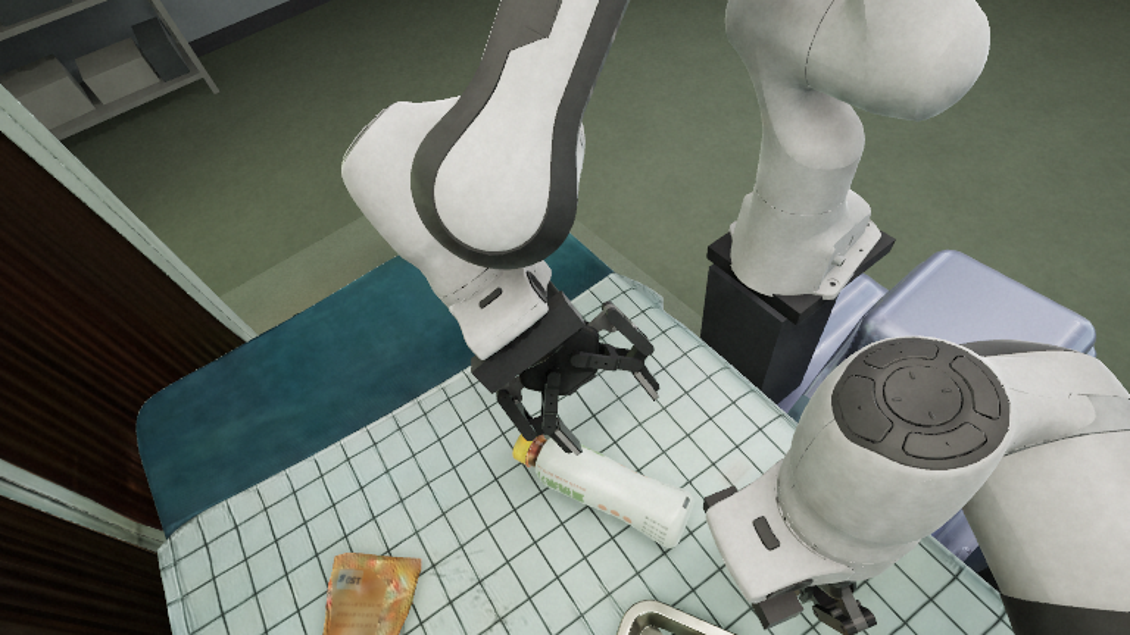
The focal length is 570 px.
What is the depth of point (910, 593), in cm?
57.3
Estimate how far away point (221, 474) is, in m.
0.75
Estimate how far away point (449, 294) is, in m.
0.45
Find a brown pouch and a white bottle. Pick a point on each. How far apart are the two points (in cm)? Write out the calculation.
Brown pouch: pixel (359, 594), depth ≈ 62.3 cm
White bottle: pixel (598, 478), depth ≈ 62.5 cm
Offset across the image ≈ 29.1 cm
Depth offset = 62.5 - 62.3 = 0.2 cm
Total distance = sqrt(offset across the image^2 + depth offset^2) = sqrt(29.1^2 + 0.2^2) = 29.1 cm
